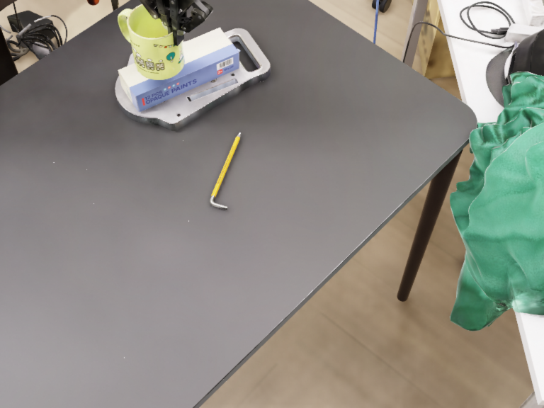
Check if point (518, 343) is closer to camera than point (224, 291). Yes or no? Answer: no
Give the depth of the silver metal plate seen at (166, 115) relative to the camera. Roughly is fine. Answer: about 4ft
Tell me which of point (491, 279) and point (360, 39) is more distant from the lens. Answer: point (360, 39)
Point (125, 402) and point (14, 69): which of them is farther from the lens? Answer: point (14, 69)
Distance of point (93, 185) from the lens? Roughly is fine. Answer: about 4ft
